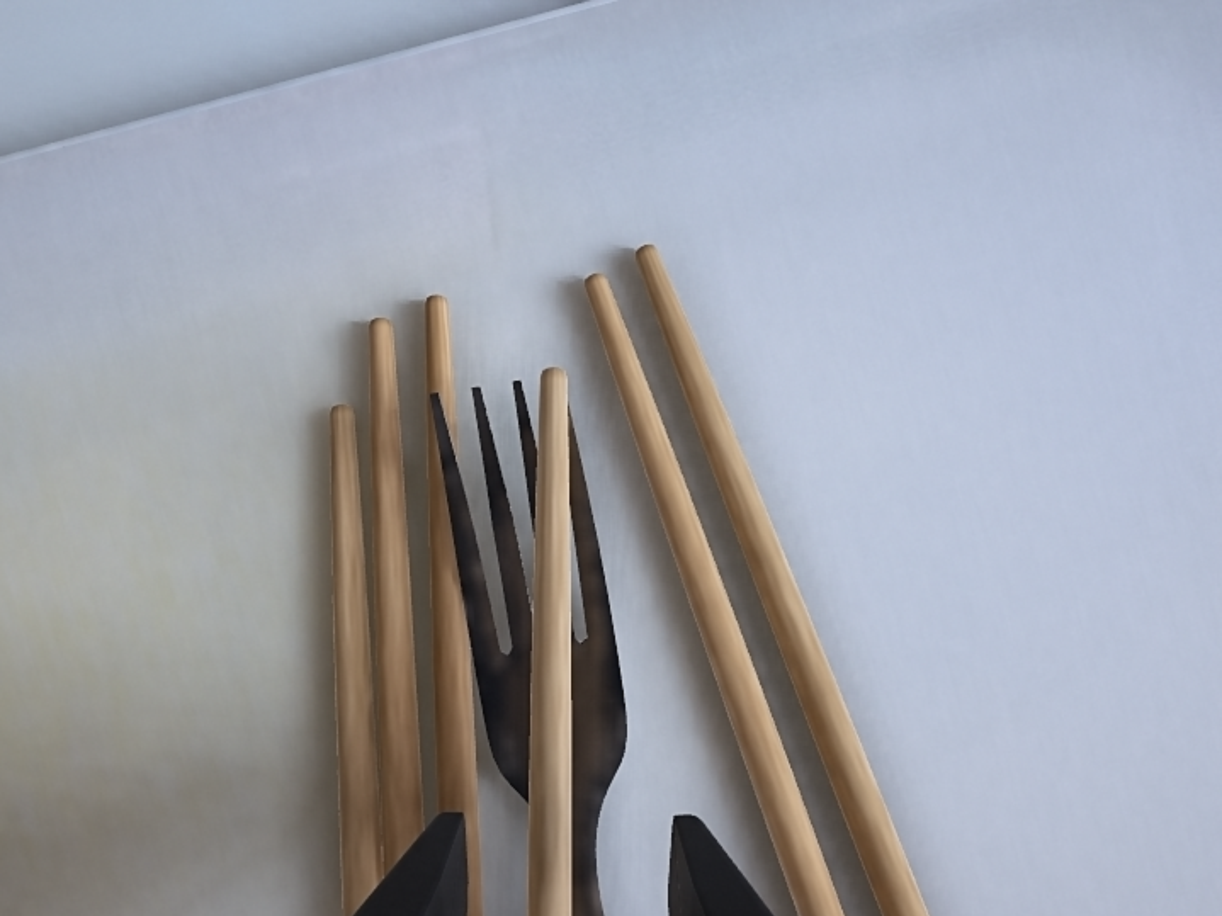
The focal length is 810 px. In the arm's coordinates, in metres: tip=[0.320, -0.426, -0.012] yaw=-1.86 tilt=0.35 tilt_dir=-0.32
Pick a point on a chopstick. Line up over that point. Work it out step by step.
Chopstick: at (551, 456)
Spot straight below the gripper: (568, 805)
Offset right in the image ≈ -0.003 m
Offset up in the image ≈ 0.049 m
Image right, in the arm's axes = (cos(yaw), sin(yaw)) = (cos(-1.86), sin(-1.86)) = (-0.285, -0.958)
Image up, in the arm's axes = (-sin(yaw), cos(yaw)) = (0.958, -0.285)
Move = offset right × image right + offset up × image up = -0.003 × (-0.285, -0.958) + 0.049 × (0.958, -0.285) = (0.048, -0.011) m
Goal = tip + move = (0.320, -0.426) + (0.048, -0.011) = (0.368, -0.437) m
Length of the move = √(0.048² + (-0.011)²) = 0.049 m
Already lined up (within 0.02 m)? 0.049 ≥ 0.02, so no
